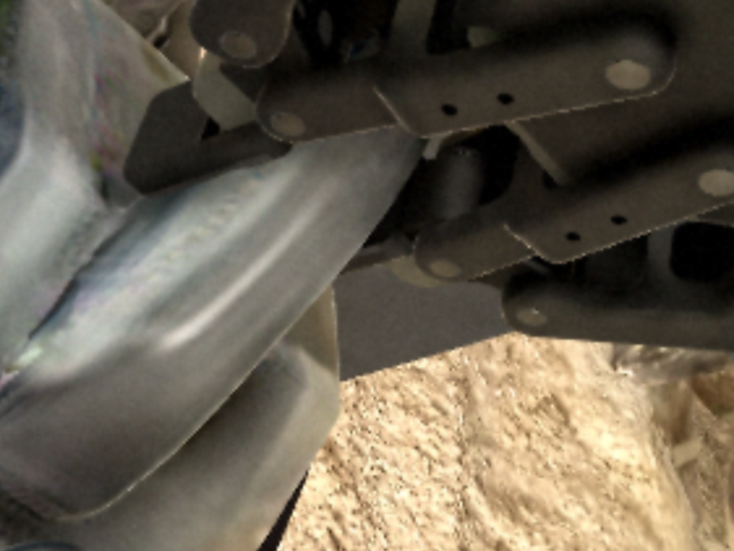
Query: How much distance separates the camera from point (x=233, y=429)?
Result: ~27.3 centimetres
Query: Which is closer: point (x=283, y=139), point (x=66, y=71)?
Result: point (x=283, y=139)
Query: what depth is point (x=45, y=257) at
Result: ~24.5 centimetres
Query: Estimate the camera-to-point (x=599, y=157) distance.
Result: ~20.9 centimetres
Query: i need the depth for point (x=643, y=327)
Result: ~24.1 centimetres
